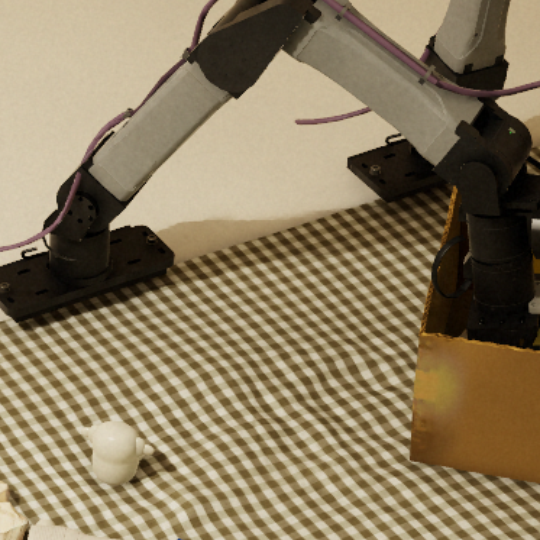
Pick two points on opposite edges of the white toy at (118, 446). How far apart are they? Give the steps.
Actual size ≈ 6.2 cm
Edges: (111, 421), (129, 480)
Size in the image = √((129 - 111)² + (480 - 421)²) = 62 px
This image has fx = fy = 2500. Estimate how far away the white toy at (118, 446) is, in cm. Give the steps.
Depth = focal length · actual size / size in the image = 2500 · 6.2 / 62 = 250.0 cm
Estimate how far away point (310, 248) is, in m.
2.70
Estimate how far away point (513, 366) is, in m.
2.32
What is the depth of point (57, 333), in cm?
259.4
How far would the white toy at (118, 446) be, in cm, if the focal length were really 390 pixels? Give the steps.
Depth = focal length · actual size / size in the image = 390 · 6.2 / 62 = 39.0 cm
